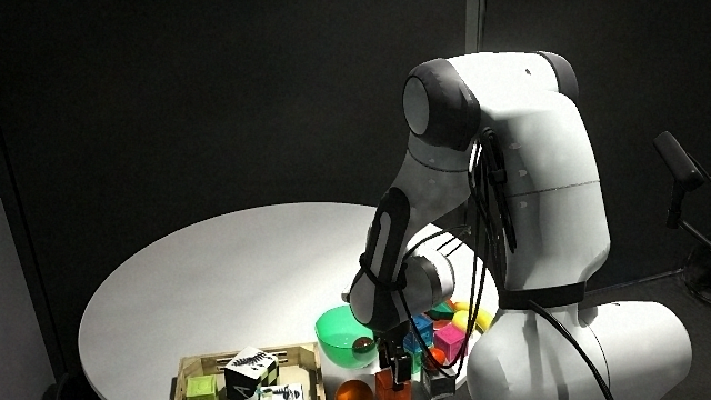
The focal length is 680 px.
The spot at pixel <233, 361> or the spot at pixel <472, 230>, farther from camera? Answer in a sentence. Between the spot at pixel <472, 230> and the spot at pixel <233, 361>, the one that lies farther from the camera is the spot at pixel <472, 230>.
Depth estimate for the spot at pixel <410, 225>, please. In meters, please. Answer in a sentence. Relative to the camera, the spot at pixel <410, 225> sits at a depth of 0.98 meters.
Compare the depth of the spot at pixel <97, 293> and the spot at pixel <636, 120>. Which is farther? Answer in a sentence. Between the spot at pixel <97, 293> and the spot at pixel <636, 120>, the greater distance from the camera belongs to the spot at pixel <636, 120>.
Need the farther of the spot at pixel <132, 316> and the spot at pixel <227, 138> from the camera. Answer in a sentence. Of the two, the spot at pixel <132, 316> and the spot at pixel <227, 138>, the farther is the spot at pixel <227, 138>.
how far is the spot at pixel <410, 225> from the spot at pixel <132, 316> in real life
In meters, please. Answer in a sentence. The estimated distance from the spot at pixel <410, 225> to the spot at pixel <132, 316> is 0.92 meters.
